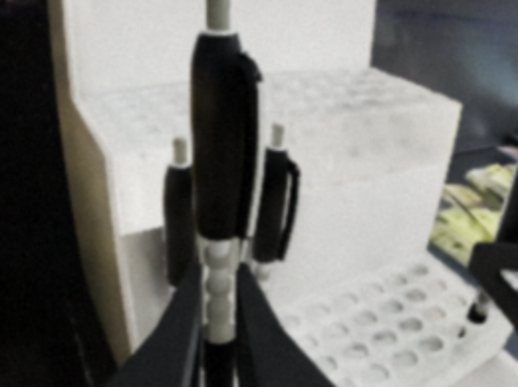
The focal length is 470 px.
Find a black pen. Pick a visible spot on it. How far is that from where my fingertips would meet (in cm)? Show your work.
Where the fingertips would meet: at (219, 278), depth ~ 12.7 cm
Black pen: at (215, 141), depth ~ 9.6 cm
Forward = object depth - fingertip depth = 9.6 - 12.7 = -3.1 cm
Right of the fingertips ~ -0.1 cm
Down from the fingertips ~ -3.3 cm
Distance = sqrt(forward**2 + right**2 + down**2) = sqrt((-3.1)**2 + (-0.1)**2 + (-3.3)**2) = 4.5 cm
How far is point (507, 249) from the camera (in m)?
0.167
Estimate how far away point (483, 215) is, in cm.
43.5
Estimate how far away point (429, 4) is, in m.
0.478
